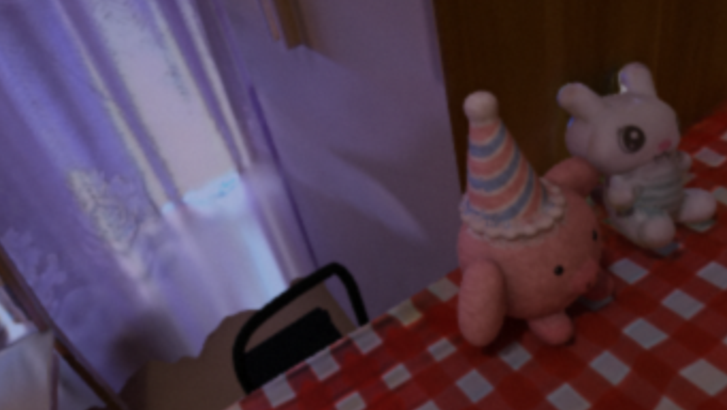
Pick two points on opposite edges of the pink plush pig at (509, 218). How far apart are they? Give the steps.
Physical size ≈ 12.1 cm
Opposite edges: (460, 218), (596, 218)
Size in the image = 596 - 460 = 136 px
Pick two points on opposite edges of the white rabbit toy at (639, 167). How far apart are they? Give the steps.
Physical size ≈ 15.2 cm
Opposite edges: (605, 96), (673, 238)
Size in the image = √((673 - 605)² + (238 - 96)²) = 157 px
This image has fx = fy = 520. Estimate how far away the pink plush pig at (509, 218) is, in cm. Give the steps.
Distance = focal length · physical size / size in the image = 520 · 12.1 / 136 = 46.3 cm
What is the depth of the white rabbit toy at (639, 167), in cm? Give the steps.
Distance = focal length · physical size / size in the image = 520 · 15.2 / 157 = 50.3 cm
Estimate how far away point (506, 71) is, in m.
0.524
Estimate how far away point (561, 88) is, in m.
0.552
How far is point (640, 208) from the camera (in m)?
0.529
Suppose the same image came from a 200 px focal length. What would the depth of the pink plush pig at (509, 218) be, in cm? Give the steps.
Distance = focal length · physical size / size in the image = 200 · 12.1 / 136 = 17.8 cm
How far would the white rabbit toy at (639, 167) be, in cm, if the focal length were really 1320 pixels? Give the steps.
Distance = focal length · physical size / size in the image = 1320 · 15.2 / 157 = 127.8 cm
